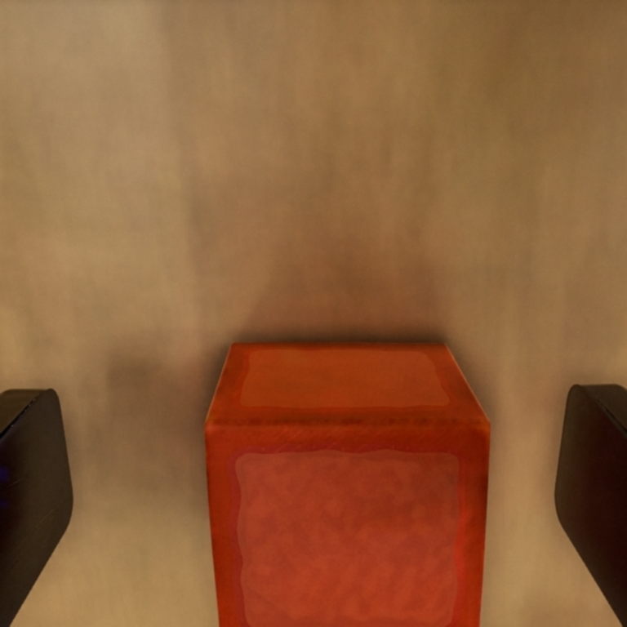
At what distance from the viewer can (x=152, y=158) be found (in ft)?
0.318

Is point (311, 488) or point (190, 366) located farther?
point (190, 366)

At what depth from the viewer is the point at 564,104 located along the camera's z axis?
95 mm

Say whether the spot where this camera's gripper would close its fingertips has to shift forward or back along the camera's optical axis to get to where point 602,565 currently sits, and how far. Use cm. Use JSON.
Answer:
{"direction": "back", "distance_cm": 2.0}

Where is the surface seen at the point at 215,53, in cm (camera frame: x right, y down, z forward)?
(-1.4, -3.8, 9.2)

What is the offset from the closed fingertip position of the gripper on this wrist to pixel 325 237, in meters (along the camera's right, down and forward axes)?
(0.002, -0.028, 0.003)

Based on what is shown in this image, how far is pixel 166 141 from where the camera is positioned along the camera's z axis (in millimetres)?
96

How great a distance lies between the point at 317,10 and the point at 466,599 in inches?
3.39

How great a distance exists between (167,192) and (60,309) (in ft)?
0.089

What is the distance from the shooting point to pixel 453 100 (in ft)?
0.310

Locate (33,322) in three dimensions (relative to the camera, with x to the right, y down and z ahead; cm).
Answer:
(-4.7, 0.1, 10.5)

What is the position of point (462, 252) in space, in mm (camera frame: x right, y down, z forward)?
(24, -10, 102)

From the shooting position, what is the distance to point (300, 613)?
0.289ft

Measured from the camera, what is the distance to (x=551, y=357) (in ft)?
0.353

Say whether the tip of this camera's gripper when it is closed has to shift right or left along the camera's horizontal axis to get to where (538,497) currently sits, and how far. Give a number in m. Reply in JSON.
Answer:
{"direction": "right", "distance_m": 0.041}

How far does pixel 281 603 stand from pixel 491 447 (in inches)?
1.86

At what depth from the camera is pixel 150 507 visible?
11.6 cm

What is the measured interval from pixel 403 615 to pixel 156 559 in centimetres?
5.3

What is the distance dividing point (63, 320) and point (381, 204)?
0.184ft

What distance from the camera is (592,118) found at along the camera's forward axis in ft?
0.313

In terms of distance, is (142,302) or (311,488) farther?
(142,302)

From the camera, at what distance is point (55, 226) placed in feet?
0.329

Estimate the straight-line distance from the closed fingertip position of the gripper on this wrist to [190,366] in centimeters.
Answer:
2.5

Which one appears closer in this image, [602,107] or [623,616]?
[623,616]

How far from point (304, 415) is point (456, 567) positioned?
0.030 metres
